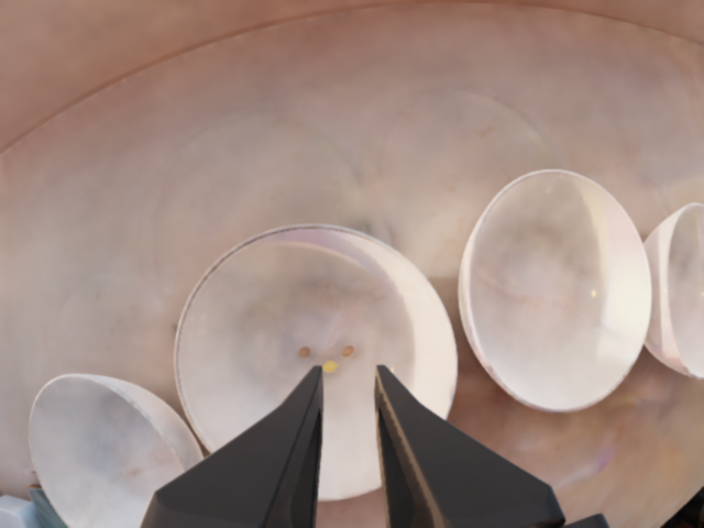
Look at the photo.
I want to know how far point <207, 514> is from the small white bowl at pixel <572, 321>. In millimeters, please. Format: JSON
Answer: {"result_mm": 215}
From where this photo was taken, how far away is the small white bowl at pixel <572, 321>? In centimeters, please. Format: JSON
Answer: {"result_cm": 18.2}
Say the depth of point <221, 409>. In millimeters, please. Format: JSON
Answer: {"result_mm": 148}
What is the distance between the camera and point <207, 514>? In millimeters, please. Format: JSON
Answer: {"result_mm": 36}
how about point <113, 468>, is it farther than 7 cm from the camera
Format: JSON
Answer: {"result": true}
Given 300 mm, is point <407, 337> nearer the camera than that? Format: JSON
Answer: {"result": true}
